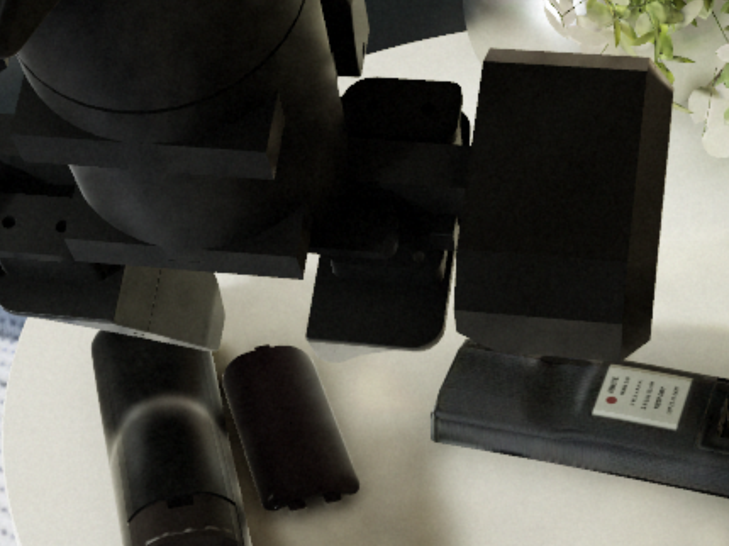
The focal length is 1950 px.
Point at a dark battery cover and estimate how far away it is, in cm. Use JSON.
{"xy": [287, 377], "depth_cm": 67.1}
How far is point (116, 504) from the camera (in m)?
0.619
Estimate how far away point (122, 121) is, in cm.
34.4
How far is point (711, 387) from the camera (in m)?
0.635
